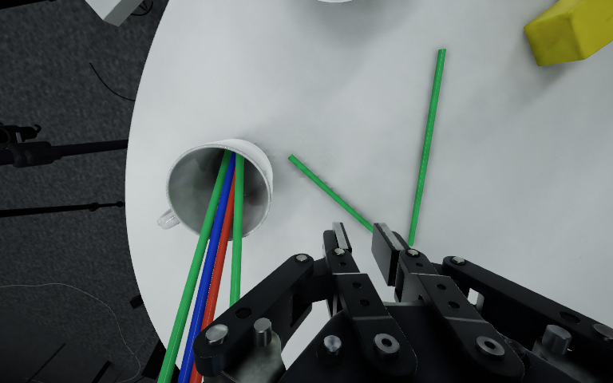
depth of the point at (x=21, y=195) (cm) = 107.0
farther target (the green straw seen at (x=412, y=230), the blue straw seen at (x=219, y=218)) = green straw
sensor-to-point at (x=556, y=349) distance (cm) = 7.7
depth to the red straw seen at (x=224, y=235) (cm) = 23.0
